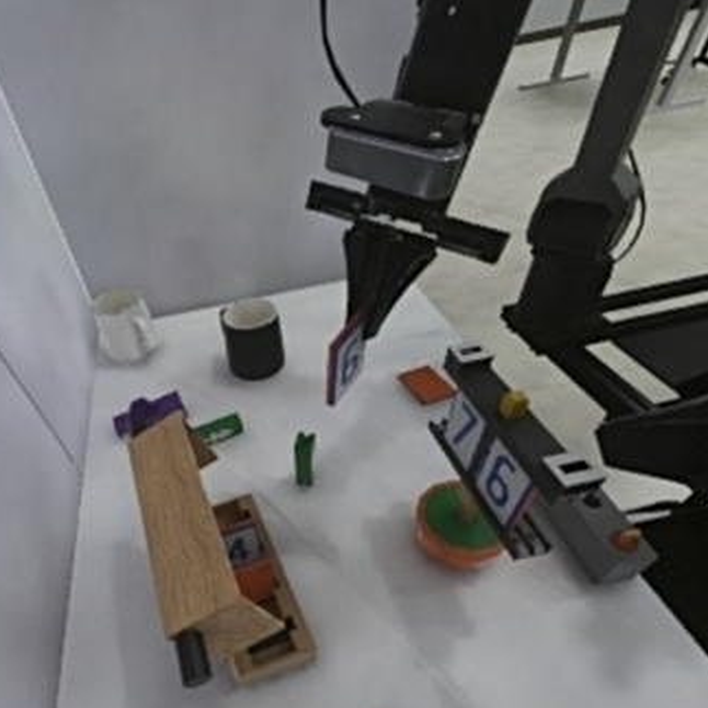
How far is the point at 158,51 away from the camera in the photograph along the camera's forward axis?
0.699 m

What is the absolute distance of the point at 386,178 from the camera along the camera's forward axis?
280 millimetres

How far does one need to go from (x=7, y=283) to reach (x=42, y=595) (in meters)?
0.350

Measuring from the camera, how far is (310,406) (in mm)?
628

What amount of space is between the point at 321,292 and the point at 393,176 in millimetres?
630

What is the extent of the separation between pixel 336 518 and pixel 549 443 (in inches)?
9.29

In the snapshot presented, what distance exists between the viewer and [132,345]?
2.257 feet

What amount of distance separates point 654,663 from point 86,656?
513 mm

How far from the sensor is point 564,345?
2.487 feet

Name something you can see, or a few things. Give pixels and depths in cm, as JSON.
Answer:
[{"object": "tile box", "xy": [237, 638], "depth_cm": 24.5}]

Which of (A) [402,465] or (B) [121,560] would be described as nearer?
(B) [121,560]

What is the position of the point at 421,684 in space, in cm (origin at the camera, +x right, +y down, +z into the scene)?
(5.9, 29.1, 32.7)

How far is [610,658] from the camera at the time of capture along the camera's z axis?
1.213ft

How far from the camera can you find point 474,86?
0.327 m

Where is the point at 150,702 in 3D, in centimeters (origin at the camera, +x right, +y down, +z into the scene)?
(-18.0, 31.0, 27.6)

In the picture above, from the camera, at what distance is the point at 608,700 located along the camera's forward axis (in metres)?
0.340
